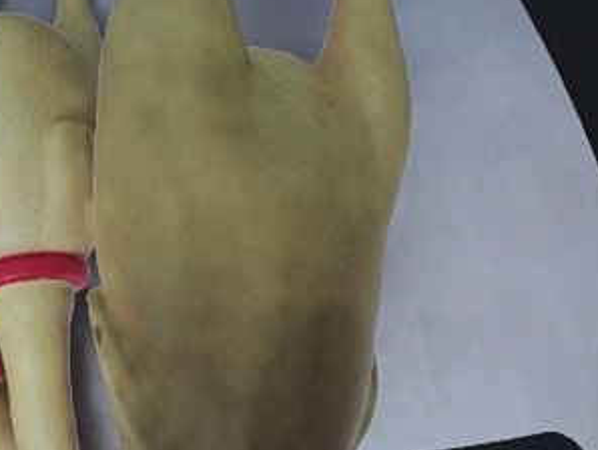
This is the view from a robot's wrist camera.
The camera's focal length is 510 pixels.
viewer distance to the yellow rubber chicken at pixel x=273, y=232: 10.3 cm
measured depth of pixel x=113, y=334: 10.6 cm
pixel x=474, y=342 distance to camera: 20.5 cm
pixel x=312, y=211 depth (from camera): 10.8 cm
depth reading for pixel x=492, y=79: 22.9 cm
